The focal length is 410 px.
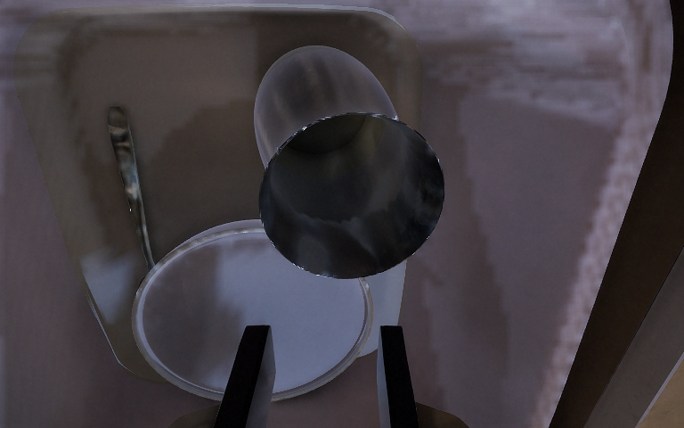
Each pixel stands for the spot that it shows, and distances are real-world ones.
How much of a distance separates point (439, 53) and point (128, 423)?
35.9 centimetres

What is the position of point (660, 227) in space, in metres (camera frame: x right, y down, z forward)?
(0.133, 0.006, 0.171)

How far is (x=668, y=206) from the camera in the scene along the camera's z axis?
16.7 centimetres

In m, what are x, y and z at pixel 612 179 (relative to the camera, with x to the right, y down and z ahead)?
(0.099, -0.013, 0.150)

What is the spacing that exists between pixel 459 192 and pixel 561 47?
110 mm

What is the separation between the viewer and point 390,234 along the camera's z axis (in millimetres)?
199

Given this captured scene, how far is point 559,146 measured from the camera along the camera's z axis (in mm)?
170

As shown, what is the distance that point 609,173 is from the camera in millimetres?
150

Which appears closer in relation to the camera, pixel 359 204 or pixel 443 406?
pixel 359 204

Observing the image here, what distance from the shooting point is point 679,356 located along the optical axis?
0.531 feet

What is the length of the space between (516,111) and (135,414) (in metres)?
0.361

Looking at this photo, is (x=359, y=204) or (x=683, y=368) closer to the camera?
(x=683, y=368)

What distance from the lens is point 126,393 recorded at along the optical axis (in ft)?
1.118

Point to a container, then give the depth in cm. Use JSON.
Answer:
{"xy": [393, 210], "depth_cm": 20.9}

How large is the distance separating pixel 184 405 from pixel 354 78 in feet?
1.020

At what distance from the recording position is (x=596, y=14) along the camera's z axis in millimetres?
127

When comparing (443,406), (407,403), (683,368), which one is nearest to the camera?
(407,403)

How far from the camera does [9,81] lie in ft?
0.743
